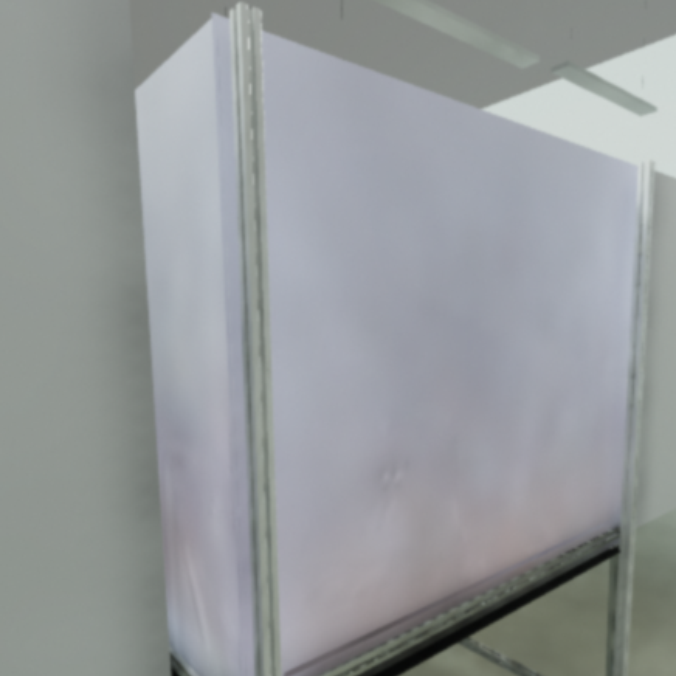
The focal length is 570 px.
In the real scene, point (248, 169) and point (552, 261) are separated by 31.5 in, point to point.
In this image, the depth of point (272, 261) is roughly 32.8 in.
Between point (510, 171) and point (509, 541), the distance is 31.0 in.
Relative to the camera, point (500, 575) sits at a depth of 47.1 in.
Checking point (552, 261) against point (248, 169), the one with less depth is point (248, 169).
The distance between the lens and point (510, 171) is 46.7 in.
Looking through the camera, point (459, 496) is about 43.5 in away.
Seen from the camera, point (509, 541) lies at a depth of 47.9 in.
